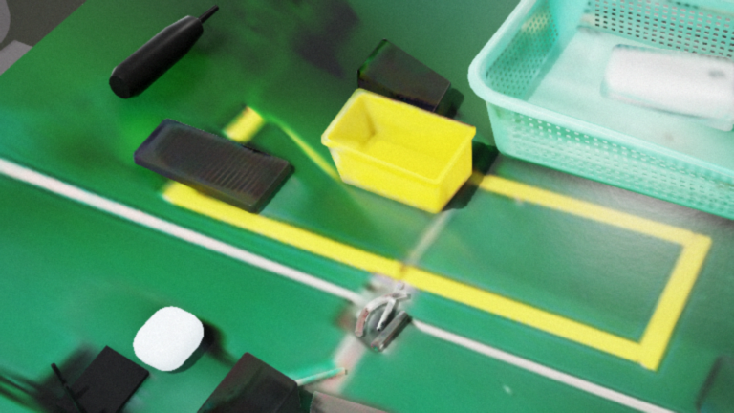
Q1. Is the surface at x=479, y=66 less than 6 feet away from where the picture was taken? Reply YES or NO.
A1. YES.

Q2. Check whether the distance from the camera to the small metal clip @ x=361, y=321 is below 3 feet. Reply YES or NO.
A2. NO.

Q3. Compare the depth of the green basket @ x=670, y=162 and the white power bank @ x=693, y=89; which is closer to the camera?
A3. The green basket.

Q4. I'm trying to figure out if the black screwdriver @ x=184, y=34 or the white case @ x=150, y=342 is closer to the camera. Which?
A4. The white case.

